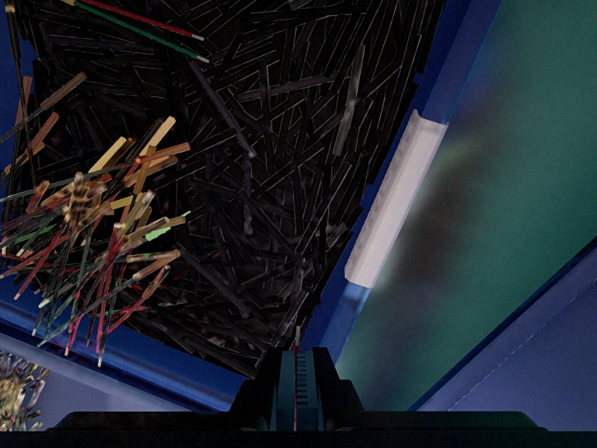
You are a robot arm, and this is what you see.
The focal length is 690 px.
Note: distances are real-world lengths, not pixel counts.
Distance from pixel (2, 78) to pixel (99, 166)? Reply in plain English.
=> Pixel (99, 166) and pixel (2, 78) sit about 2.2 inches from each other.
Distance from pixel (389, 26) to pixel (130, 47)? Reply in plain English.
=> Pixel (130, 47) and pixel (389, 26) sit about 2.7 inches from each other.
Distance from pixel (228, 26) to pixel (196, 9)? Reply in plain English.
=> Pixel (196, 9) and pixel (228, 26) sit about 0.4 inches from each other.
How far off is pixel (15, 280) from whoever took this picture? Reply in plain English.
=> In this image, the depth of pixel (15, 280) is roughly 8.6 inches.
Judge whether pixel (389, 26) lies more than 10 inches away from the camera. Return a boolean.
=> False
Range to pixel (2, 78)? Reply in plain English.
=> The camera sees pixel (2, 78) at a depth of 8.5 inches.
